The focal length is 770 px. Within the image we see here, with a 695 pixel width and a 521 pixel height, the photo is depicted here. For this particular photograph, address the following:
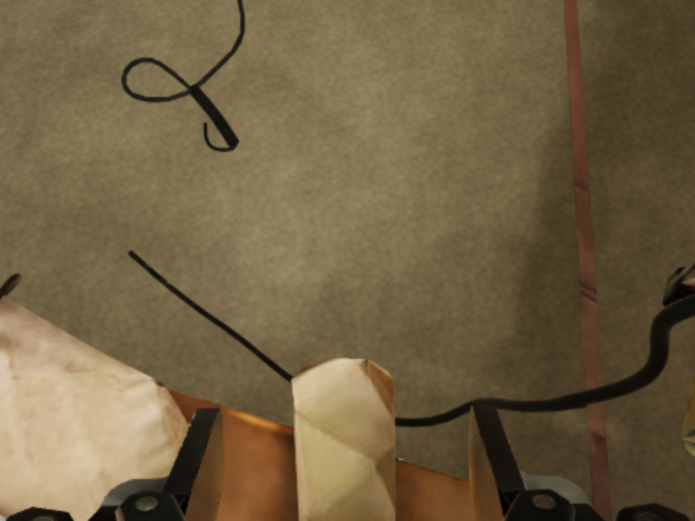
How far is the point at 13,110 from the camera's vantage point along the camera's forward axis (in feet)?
4.178

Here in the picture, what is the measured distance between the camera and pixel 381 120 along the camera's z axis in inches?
49.57

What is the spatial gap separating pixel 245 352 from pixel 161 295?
0.510 ft

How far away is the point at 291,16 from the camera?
1.348 meters

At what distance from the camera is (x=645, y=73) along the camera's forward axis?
1293mm

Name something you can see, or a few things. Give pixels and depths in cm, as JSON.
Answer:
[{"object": "pale chunk", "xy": [329, 485], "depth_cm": 25.0}]

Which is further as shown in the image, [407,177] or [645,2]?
[645,2]

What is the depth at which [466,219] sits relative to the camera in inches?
46.65

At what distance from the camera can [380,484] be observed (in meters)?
0.251

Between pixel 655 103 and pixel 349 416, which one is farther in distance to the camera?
pixel 655 103

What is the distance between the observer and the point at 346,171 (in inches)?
48.07

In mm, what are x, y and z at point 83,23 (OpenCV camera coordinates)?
(-461, -413, 1346)

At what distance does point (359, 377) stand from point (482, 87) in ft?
3.588

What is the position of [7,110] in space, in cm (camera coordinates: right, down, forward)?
(-56.1, -24.8, 127.3)

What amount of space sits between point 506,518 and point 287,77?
1.213m

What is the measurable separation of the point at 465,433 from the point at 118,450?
32.65 inches

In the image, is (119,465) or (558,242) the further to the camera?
(558,242)

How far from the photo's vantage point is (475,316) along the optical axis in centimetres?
112.1
